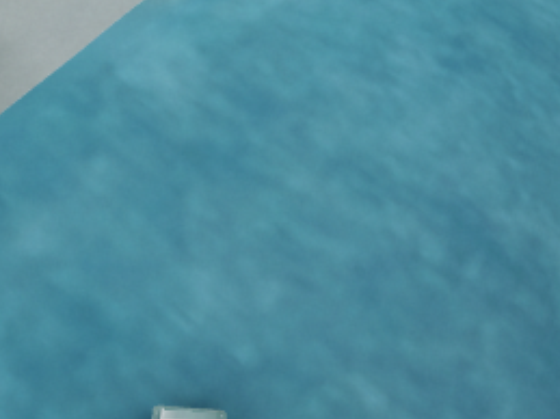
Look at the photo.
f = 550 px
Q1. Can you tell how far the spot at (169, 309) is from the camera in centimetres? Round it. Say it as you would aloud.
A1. Nineteen centimetres

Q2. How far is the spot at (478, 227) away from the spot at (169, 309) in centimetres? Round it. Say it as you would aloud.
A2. Thirteen centimetres

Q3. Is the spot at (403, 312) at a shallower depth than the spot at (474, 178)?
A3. Yes

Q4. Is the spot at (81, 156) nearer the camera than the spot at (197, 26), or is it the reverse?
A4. The spot at (81, 156)

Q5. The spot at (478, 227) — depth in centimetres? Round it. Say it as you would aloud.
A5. Twenty-three centimetres

